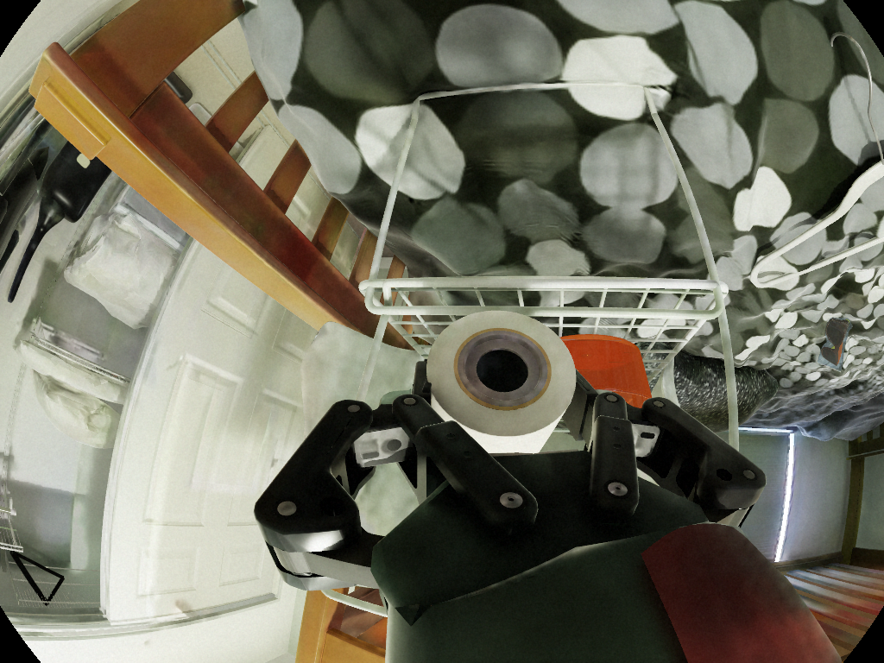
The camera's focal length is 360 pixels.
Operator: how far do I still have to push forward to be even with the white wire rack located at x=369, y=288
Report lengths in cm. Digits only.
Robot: 8.4
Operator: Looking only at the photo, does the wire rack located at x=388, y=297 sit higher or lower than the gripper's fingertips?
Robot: higher
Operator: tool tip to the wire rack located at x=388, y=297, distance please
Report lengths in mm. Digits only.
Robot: 98
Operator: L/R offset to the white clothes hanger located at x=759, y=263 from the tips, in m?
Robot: 0.350 to the right
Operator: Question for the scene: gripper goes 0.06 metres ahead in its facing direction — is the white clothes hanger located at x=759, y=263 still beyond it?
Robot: yep
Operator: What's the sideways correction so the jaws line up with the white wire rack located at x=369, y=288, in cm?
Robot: 7.1 to the left
